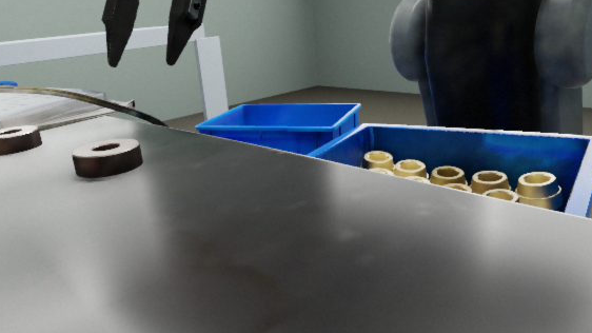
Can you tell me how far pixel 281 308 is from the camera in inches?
5.70

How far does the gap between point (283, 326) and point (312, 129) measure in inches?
33.62

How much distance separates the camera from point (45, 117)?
45.5 centimetres

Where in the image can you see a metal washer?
(110, 157)

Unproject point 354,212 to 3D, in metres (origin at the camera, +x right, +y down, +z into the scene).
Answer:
(0.025, 0.019, 0.206)

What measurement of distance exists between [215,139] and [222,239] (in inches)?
6.43

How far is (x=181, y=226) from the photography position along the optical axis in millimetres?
207

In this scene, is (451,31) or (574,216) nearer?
(574,216)

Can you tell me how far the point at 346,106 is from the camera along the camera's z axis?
3.880 feet

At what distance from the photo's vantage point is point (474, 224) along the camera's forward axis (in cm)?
18.6

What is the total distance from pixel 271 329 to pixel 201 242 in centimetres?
6.4

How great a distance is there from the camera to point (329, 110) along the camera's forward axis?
120.1 cm

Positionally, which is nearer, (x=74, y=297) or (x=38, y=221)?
(x=74, y=297)

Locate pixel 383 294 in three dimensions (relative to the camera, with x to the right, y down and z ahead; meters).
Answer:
(0.026, 0.038, 0.147)

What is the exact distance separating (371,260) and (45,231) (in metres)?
0.144

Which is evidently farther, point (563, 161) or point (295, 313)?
point (563, 161)

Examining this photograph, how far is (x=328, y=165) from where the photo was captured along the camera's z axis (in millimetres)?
268

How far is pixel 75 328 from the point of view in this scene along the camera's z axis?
0.470ft
